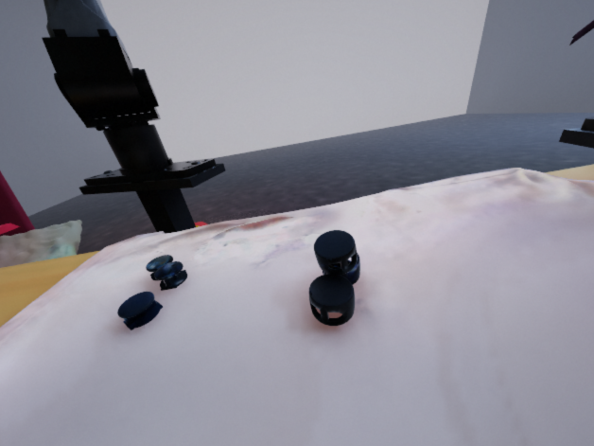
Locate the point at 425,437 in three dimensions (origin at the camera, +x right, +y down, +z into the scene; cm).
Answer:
(2.9, 4.8, 4.7)

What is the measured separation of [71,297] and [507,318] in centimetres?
19.2

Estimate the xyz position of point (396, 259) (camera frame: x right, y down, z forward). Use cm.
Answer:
(4.7, 1.8, 10.0)

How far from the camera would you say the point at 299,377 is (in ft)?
0.200

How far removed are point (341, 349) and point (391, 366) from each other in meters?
0.014

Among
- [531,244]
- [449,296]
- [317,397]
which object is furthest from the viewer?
[531,244]

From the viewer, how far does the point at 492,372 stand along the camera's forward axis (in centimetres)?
5.7

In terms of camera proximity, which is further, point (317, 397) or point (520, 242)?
point (520, 242)

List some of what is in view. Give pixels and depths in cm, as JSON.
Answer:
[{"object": "black cylinder", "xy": [327, 244], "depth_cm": 8.2}, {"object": "dark plastic component", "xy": [144, 305], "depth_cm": 8.5}]

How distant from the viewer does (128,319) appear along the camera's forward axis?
8.5 cm

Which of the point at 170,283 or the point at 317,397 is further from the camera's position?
the point at 170,283

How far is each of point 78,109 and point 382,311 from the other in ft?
1.195

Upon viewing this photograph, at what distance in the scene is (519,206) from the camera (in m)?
0.122

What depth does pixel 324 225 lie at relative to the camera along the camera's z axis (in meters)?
0.138

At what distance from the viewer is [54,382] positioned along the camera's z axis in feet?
0.230

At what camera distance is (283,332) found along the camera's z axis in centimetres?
7.4

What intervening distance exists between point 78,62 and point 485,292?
395mm

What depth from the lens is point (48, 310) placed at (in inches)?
4.06
